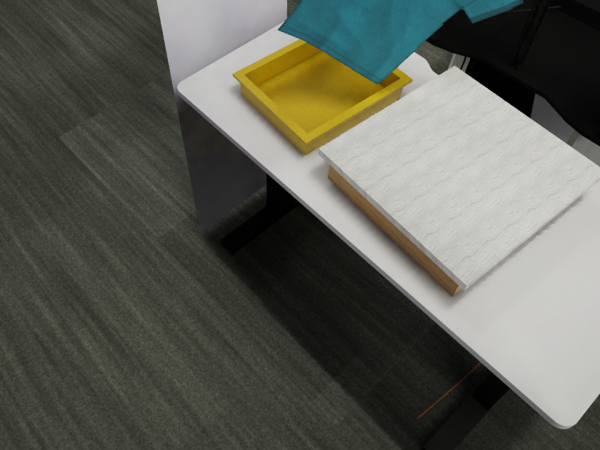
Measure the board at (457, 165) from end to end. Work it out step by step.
Physical span ≈ 43.1 cm
Opposite edges: (392, 103), (531, 236)
Apparent span = √((531 - 392)² + (236 - 103)²) = 192 px
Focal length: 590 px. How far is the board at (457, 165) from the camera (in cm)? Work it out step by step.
Distance = focal length × physical span / apparent span = 590 × 43.1 / 192 = 132.4 cm
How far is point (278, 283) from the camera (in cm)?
207.2
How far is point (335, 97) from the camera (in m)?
1.570
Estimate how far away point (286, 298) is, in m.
2.038
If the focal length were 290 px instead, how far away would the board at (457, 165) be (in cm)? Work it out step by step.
Distance = focal length × physical span / apparent span = 290 × 43.1 / 192 = 65.1 cm
